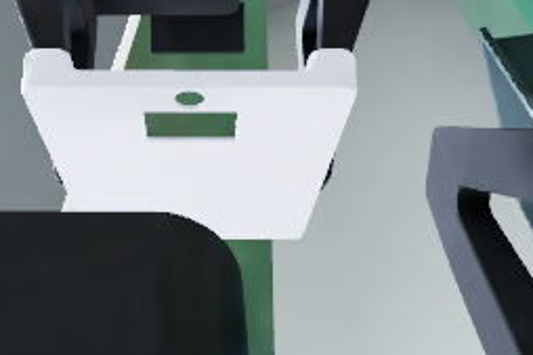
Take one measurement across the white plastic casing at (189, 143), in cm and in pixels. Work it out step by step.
True size ≈ 6.6 cm
Edges: (46, 143), (337, 143)
Size in the image = 337 - 46 = 291 px
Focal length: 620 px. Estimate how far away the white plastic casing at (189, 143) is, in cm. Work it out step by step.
Depth = focal length × true size / size in the image = 620 × 6.6 / 291 = 14.1 cm
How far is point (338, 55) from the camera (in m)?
0.12
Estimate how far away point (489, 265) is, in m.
0.10
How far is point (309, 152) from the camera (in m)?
0.14
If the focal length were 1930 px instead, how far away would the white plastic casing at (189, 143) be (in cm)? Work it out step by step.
Depth = focal length × true size / size in the image = 1930 × 6.6 / 291 = 43.8 cm
